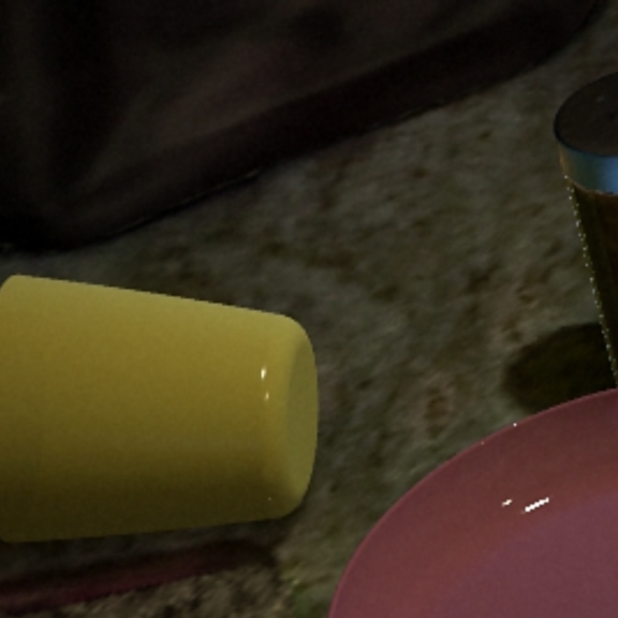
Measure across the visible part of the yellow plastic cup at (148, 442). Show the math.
True span ≈ 6.8 cm
Endpoints: (148, 291), (148, 531)
Span in pixels = 531 - 291 = 240 px
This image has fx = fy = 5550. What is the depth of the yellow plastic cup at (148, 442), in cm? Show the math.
Depth = focal length × true span / span in pixels = 5550 × 6.8 / 240 = 157.2 cm
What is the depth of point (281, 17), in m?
1.732
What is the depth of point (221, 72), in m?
1.723
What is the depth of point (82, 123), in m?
1.716
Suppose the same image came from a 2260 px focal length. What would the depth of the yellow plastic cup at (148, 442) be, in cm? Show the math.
Depth = focal length × true span / span in pixels = 2260 × 6.8 / 240 = 64.0 cm
